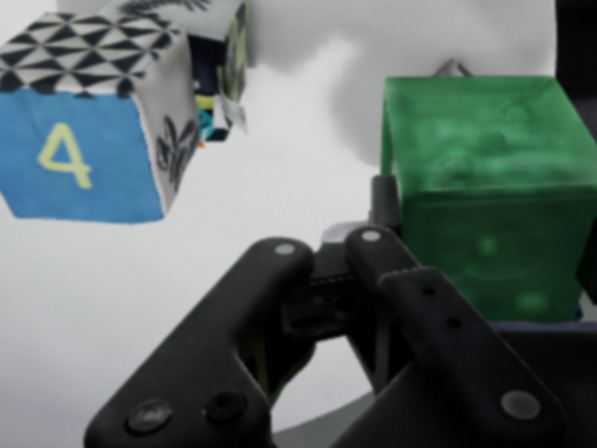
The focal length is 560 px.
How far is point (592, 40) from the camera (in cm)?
118.2
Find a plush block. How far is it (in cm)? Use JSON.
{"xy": [58, 89], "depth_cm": 23.7}
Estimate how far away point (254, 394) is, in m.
0.08
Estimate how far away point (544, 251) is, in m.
0.15
